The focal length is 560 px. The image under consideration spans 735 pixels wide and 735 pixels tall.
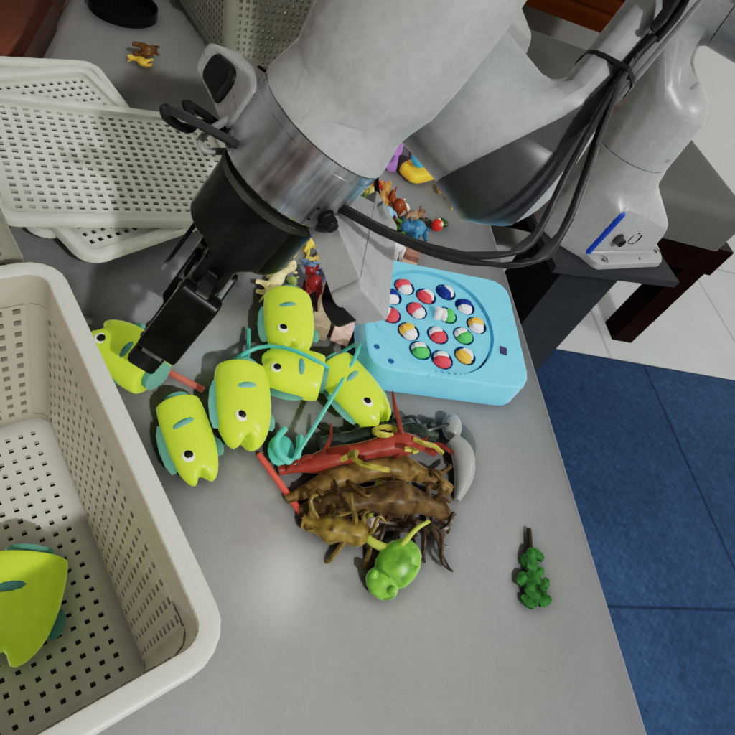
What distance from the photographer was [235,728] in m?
0.357

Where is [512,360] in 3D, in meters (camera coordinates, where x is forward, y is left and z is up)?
(0.596, -0.154, 0.007)

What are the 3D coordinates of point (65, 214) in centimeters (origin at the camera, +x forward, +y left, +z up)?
(51.1, 27.5, 13.9)

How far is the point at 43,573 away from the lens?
34.2 centimetres

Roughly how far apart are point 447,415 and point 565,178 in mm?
274

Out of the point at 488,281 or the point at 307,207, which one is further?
the point at 488,281

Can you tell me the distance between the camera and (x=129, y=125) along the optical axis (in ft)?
2.057

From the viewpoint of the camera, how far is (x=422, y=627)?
433 millimetres

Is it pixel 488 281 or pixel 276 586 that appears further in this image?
pixel 488 281

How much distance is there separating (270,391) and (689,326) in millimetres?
1526

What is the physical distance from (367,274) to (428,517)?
0.786 ft

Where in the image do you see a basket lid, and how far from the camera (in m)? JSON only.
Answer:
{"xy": [120, 217], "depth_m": 0.538}

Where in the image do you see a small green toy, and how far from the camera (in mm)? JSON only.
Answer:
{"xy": [543, 601], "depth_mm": 467}

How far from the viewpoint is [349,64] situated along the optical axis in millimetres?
280

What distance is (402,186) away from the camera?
2.609 ft

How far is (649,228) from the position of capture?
82.9 cm

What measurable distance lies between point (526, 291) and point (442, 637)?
66.2cm

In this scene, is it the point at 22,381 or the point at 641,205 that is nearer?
the point at 22,381

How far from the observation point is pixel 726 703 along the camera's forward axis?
950mm
